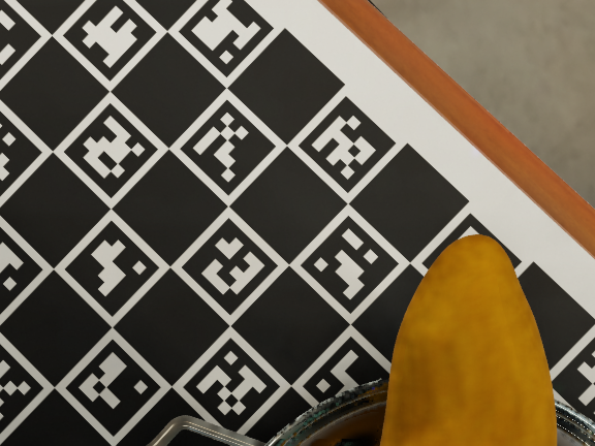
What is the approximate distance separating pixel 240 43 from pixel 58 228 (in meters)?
0.062

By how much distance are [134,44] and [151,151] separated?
26 millimetres

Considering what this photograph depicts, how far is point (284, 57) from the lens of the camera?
20.3 cm

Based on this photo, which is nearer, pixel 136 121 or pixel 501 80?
pixel 136 121

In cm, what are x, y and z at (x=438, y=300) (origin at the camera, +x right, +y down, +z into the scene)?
(2.3, 1.3, 13.8)

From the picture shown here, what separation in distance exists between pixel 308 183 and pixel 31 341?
0.076 m

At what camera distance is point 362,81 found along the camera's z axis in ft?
0.662

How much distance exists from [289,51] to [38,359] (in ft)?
0.312

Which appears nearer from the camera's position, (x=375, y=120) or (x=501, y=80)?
(x=375, y=120)

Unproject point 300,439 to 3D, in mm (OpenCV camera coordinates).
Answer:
(1, 44, 172)

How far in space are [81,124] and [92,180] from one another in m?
0.014

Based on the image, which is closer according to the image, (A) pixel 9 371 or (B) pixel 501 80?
(A) pixel 9 371

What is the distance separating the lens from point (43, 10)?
0.206 m

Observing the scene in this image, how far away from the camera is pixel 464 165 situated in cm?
20.0

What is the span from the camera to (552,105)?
82.2 centimetres

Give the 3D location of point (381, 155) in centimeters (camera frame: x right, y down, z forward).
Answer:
(2.0, -1.6, 20.1)

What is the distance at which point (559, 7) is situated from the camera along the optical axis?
829 mm

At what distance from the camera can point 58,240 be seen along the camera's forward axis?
8.02 inches

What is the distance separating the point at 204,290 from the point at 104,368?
1.18 inches

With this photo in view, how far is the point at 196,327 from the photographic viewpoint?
201 millimetres

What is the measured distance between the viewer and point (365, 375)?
19.9 cm
